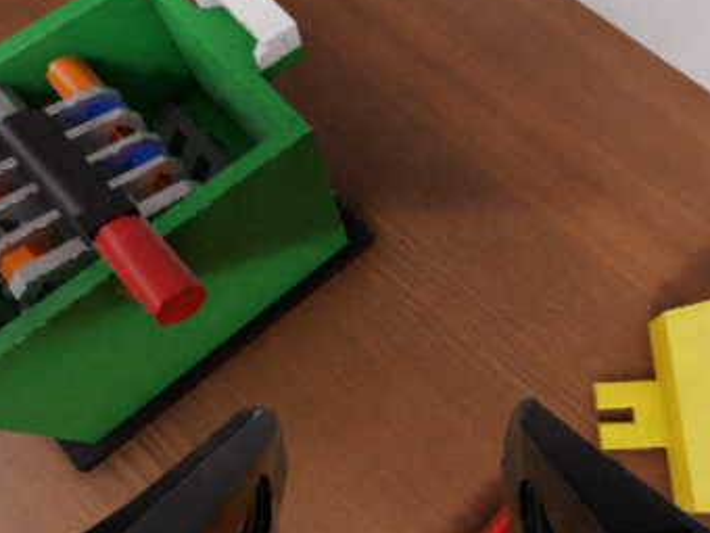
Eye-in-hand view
From where the picture was taken, the green toy machine at pixel x=124, y=291 is about 222 mm away.
Weighing the spot at pixel x=28, y=302 against the spot at pixel x=113, y=379 for camera distance, the nearer is the spot at pixel x=28, y=302.
The spot at pixel x=610, y=454 is at a depth of 267 mm.
The spot at pixel x=57, y=394 is at a depth of 247 mm.
In this image, the depth of the spot at pixel x=458, y=504 is roughly 269 mm.
The spot at pixel x=566, y=157 lies at roughly 340 mm from the camera.
distance from the green toy machine at pixel x=124, y=291 to the spot at pixel x=566, y=157 is roughly 262 mm
